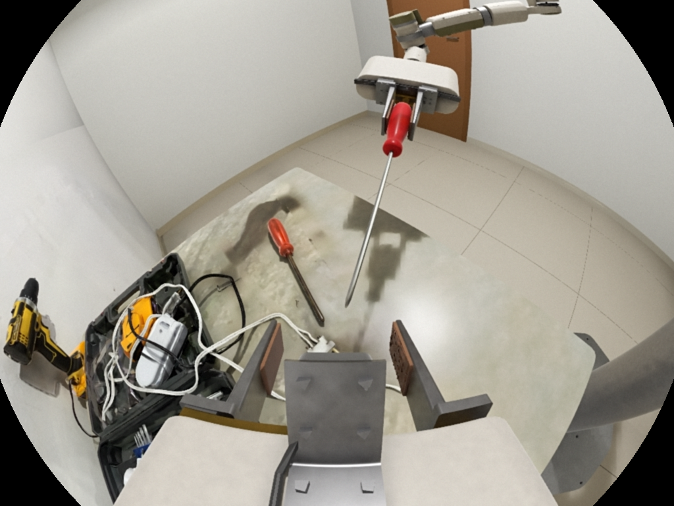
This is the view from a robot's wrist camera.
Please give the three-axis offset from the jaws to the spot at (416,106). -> Right by 10 centimeters; up by 21 centimeters; forward by 14 centimeters
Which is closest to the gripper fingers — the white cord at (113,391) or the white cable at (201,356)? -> The white cable
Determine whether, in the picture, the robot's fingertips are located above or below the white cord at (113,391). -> Above
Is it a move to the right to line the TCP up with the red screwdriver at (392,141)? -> Yep
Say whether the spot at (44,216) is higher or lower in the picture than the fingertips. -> Higher
